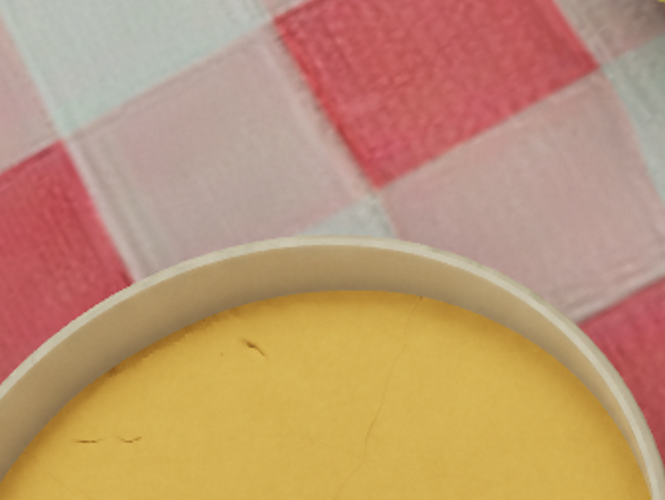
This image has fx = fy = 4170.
[request] What's the distance from my viewpoint to the spot at pixel (172, 376), in mm? Digits only.
[reply] 611
[request] What distance separates the spot at pixel (107, 317) from the camera, in mm? Digits only.
[reply] 608
[request] What is the distance between the camera and the spot at pixel (152, 467), in mm? Digits only.
[reply] 604
[request] Estimate how far the spot at pixel (152, 467) lies from the spot at pixel (147, 117) in the physical scene. In mm, please. Digits only.
[reply] 104
[request] how far away is the spot at pixel (606, 176) from the camera in this shot
In mm, please. Digits only.
[reply] 662
[request] I'd like to know the distance between the spot at pixel (172, 376) and the spot at pixel (553, 147). In mm, please. Digits only.
[reply] 88
[request] Measure the spot at pixel (91, 287) to the spot at pixel (107, 317), straight line. In mm, please. Digits only.
[reply] 73
